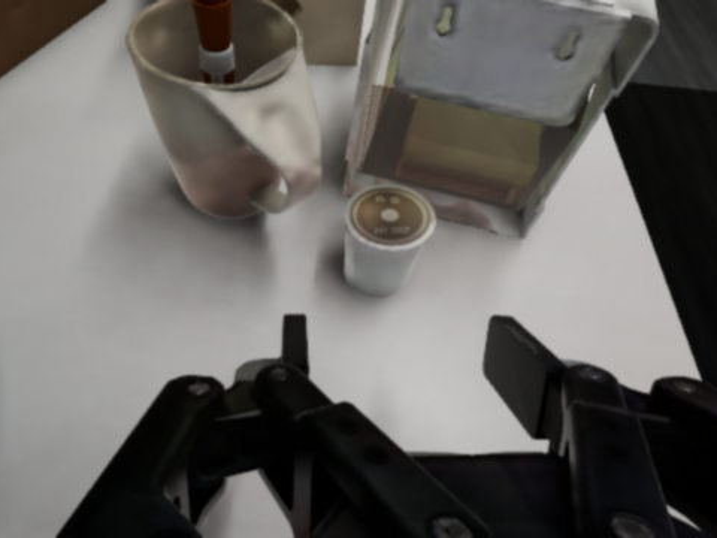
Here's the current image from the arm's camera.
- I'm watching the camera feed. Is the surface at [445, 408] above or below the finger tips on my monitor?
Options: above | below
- below
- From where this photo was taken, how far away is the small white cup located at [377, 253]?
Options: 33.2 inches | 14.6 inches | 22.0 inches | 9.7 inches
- 9.7 inches
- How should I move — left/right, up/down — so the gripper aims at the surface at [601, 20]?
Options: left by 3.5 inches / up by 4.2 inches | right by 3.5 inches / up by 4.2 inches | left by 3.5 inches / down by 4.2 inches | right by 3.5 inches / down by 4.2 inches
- right by 3.5 inches / up by 4.2 inches
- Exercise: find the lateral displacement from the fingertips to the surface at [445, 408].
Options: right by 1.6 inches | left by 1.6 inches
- right by 1.6 inches
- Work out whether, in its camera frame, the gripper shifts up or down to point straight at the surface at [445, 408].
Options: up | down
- down
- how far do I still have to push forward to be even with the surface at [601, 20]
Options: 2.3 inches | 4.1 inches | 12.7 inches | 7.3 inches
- 2.3 inches
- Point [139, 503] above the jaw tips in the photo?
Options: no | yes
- no
